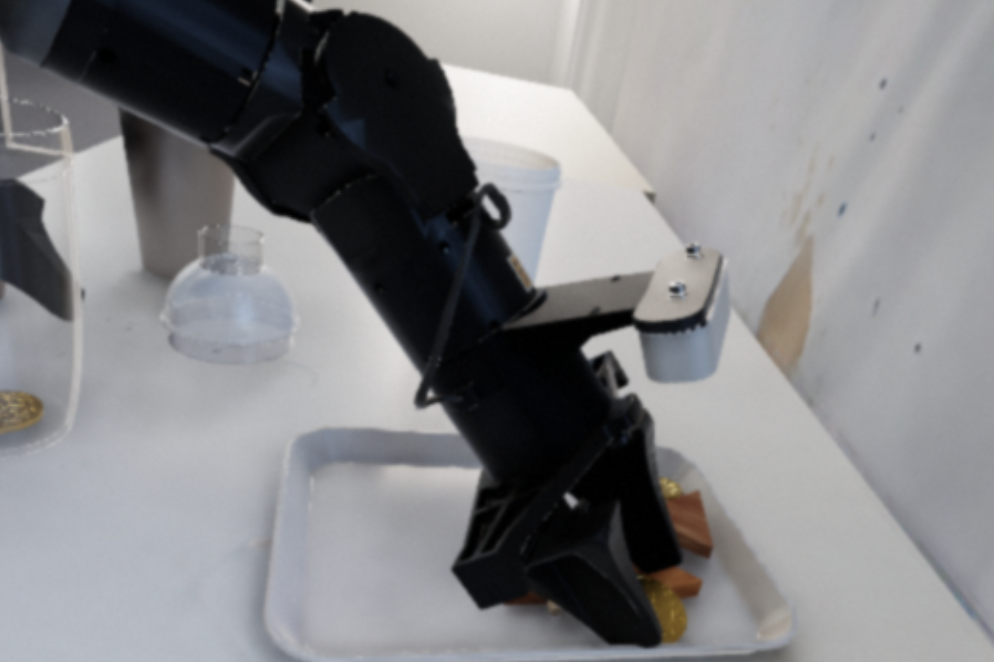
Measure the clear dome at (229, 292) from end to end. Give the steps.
Real span ≈ 9.5 cm
Edge pixels: (229, 225), (229, 364)
Span in pixels = 364 − 225 = 139 px
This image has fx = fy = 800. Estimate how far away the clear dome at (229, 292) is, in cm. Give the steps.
Distance from the camera = focal length × real span ÷ span in pixels = 800 × 9.5 ÷ 139 = 54.7 cm
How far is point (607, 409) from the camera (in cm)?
31.7
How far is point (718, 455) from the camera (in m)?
0.540
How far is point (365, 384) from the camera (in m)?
0.529
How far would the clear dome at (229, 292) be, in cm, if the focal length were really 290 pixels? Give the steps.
Distance from the camera = focal length × real span ÷ span in pixels = 290 × 9.5 ÷ 139 = 19.8 cm
